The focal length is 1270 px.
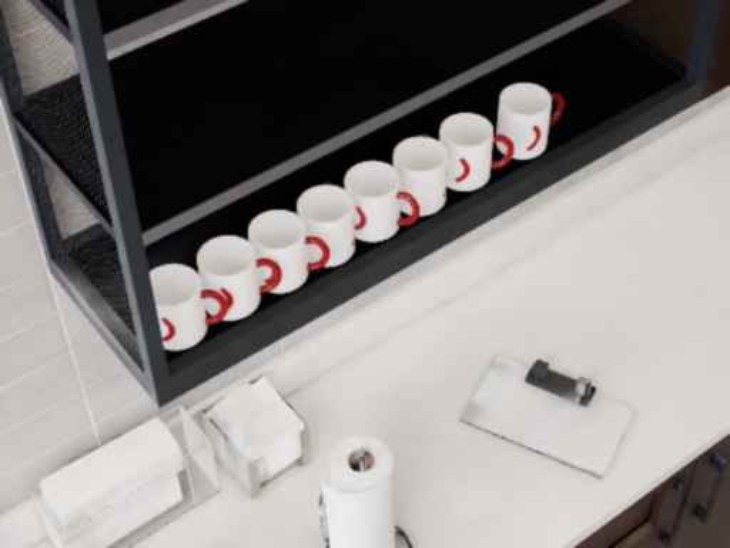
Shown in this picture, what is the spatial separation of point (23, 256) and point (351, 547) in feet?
2.35

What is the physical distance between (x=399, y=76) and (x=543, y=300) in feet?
3.51

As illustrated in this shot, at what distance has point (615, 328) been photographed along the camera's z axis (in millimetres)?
2657

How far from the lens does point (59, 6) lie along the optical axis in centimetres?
137.5

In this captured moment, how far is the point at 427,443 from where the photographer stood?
2.47 metres

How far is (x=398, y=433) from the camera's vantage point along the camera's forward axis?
8.153ft

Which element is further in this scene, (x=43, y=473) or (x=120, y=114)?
(x=43, y=473)

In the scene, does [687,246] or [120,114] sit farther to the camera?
[687,246]

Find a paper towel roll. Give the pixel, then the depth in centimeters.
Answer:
(368, 508), 205.0 centimeters

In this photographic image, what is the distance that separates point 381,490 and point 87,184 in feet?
2.40

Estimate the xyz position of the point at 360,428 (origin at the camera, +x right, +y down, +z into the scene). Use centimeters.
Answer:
(-1.0, 30.3, 249.3)

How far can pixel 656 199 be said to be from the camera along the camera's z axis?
2.92 metres

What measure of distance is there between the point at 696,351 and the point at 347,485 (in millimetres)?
939

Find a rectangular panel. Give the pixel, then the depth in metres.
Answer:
[572, 427], 2.480 metres

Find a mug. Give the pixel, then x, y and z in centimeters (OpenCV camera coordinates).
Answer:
[233,257], at (-19.1, -2.4, 183.9)

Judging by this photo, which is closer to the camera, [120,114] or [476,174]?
[120,114]

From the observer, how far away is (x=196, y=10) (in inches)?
54.95

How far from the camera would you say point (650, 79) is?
7.184 ft

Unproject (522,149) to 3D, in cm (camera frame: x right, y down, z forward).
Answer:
(25.2, -19.9, 203.1)

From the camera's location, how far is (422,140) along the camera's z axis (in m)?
1.95
